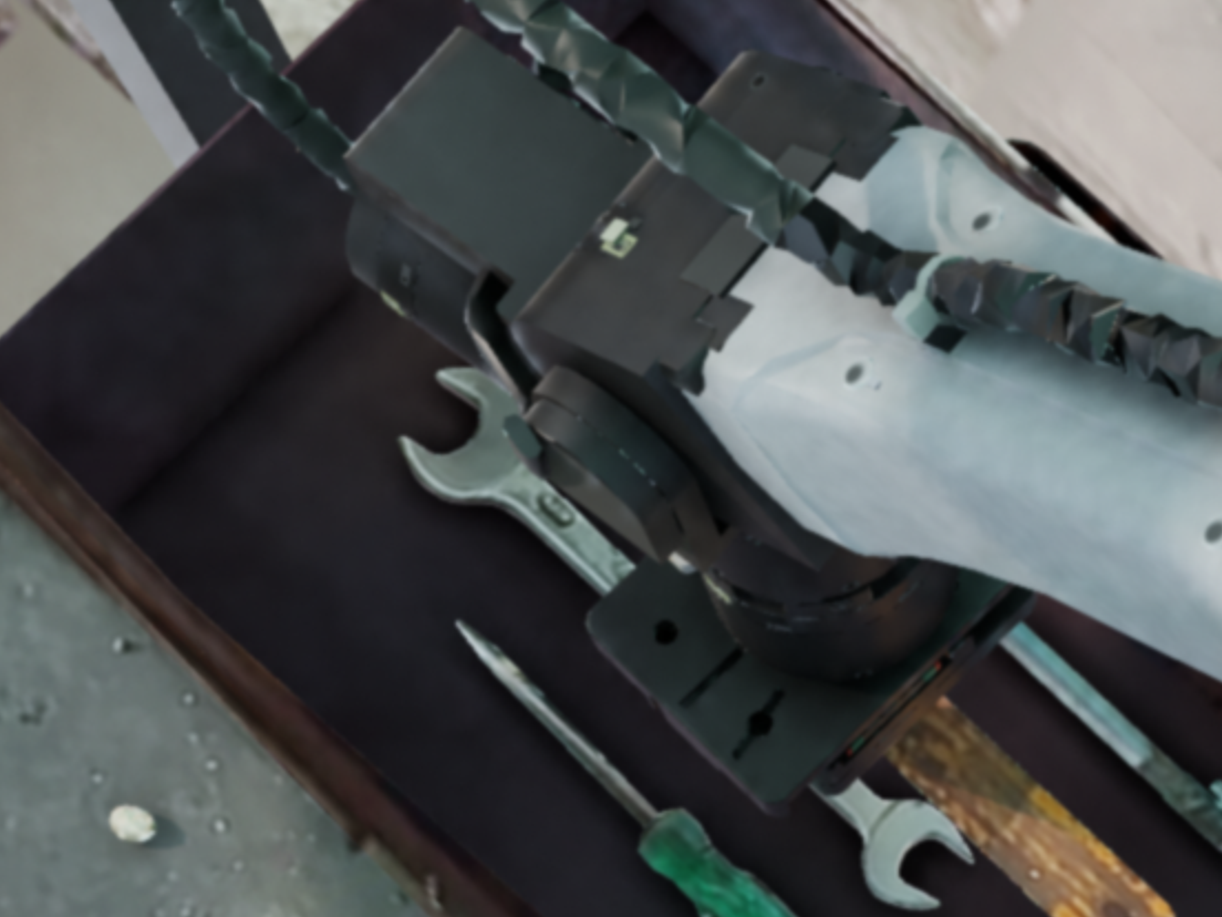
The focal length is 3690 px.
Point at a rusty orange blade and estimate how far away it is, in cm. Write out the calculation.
Location: (986, 794)
Edges: (1005, 872), (1064, 808)
Size in the image = √((1064 - 1005)² + (872 - 808)²) = 87 px
Real size ≈ 2.2 cm
Distance from the camera = focal length · real size / size in the image = 3690 · 2.2 / 87 = 93.3 cm
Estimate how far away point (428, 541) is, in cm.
104.3
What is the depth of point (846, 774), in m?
0.834
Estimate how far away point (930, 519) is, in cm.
61.6
